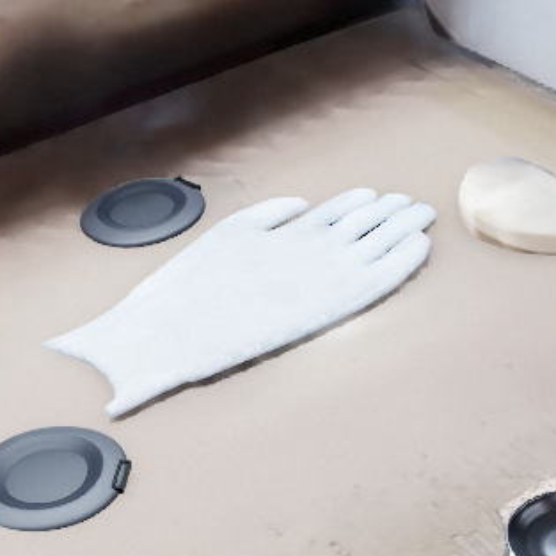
Next: the dark round disc @ 16,482 or point 457,183, which is closer to the camera?
A) the dark round disc @ 16,482
B) point 457,183
A
What's the as-the-crow-flies distance from the dark round disc @ 16,482 to the white cotton glove @ 157,329?
A) 203 mm
B) 386 mm
C) 56 mm
D) 106 mm
D
At what distance from the camera does the white cotton glove @ 157,329 appear?
A) 673 mm
B) 315 mm
A
From point 6,492, how far is point 288,265?
A) 516 mm
B) 367 mm
C) 185 mm
D) 261 mm
C
Relative to the camera, is point 150,103 farther off than point 206,398?
A) No
B) Yes
B
Taking depth into account, what's the distance between point 150,103 and point 206,398?
A) 299 mm
B) 182 mm
A
From the camera's viewpoint, is point 6,492 closer in than point 288,265?
A) No
B) Yes
B
